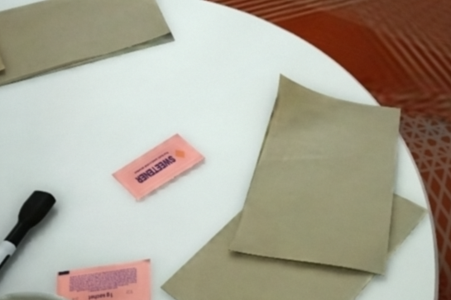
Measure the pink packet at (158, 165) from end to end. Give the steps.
Real size ≈ 6.2 cm
Edge pixels: (124, 187), (191, 145)
Apparent size = √((191 − 124)² + (187 − 145)²) = 79 px
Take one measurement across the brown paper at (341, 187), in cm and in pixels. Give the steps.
Real size ≈ 10.7 cm
Edge pixels: (256, 163), (392, 202)
Apparent size = √((392 − 256)² + (202 − 163)²) = 141 px
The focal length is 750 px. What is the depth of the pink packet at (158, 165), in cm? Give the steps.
Distance = focal length × real size ÷ apparent size = 750 × 6.2 ÷ 79 = 58.9 cm
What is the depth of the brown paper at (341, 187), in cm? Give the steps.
Distance = focal length × real size ÷ apparent size = 750 × 10.7 ÷ 141 = 56.9 cm
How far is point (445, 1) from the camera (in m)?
1.131
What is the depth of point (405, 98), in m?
1.003
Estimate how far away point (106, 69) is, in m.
0.651
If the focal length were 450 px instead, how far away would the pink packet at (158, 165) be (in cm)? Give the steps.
Distance = focal length × real size ÷ apparent size = 450 × 6.2 ÷ 79 = 35.3 cm
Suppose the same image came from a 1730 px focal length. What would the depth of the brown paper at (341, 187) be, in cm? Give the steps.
Distance = focal length × real size ÷ apparent size = 1730 × 10.7 ÷ 141 = 131.3 cm
